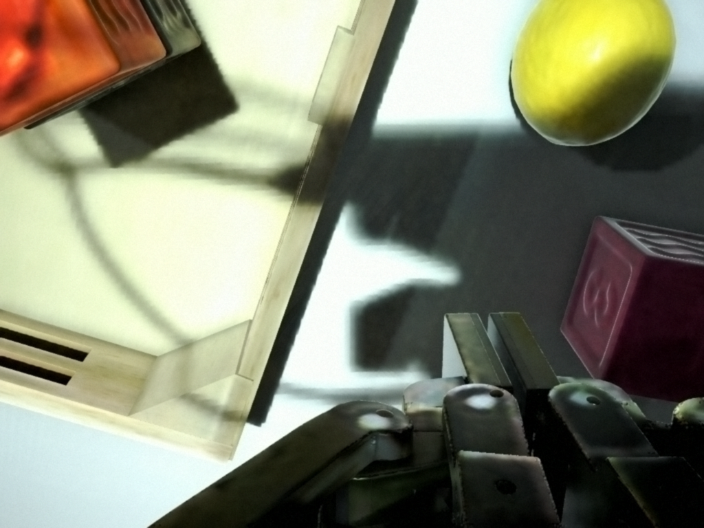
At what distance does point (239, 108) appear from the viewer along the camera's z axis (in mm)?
283

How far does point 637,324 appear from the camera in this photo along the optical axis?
0.857 feet

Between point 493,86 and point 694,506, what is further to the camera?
point 493,86

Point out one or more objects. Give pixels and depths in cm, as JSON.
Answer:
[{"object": "lemon", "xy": [579, 62], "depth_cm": 23.4}]

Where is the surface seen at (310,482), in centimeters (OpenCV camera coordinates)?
(-0.5, 2.9, 9.9)

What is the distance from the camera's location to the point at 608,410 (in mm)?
119

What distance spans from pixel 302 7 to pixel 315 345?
5.39 inches

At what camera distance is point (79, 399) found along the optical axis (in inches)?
10.66

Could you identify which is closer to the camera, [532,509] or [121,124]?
[532,509]

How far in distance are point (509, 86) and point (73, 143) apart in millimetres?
168

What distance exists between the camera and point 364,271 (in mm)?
310

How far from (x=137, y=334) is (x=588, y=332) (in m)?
0.183

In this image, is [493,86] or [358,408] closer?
[358,408]

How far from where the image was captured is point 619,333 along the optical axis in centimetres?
26.3

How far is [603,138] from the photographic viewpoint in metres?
0.254

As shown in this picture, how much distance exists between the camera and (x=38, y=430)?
332 millimetres

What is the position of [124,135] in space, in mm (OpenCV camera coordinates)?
(-87, -49, 286)

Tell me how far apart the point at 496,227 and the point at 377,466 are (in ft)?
0.669
